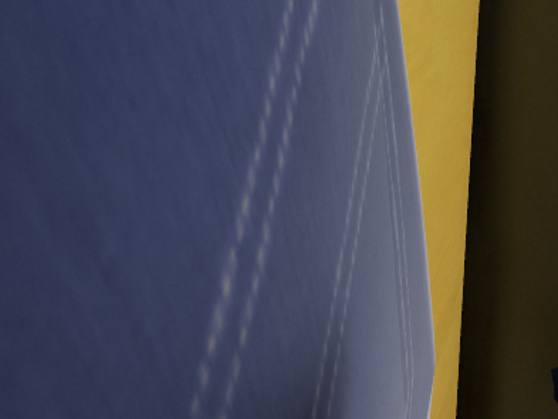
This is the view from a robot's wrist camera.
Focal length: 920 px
Query: Should the TCP slide left or right to align with the spot at (x=415, y=398)?
Result: right
Query: Should the TCP slide left or right to align with the spot at (x=351, y=74)?
Result: right
Query: In the approach direction, what's the distance between the fingertips and the spot at (x=415, y=398)? Measure in cm. Number only.
Result: 9.8
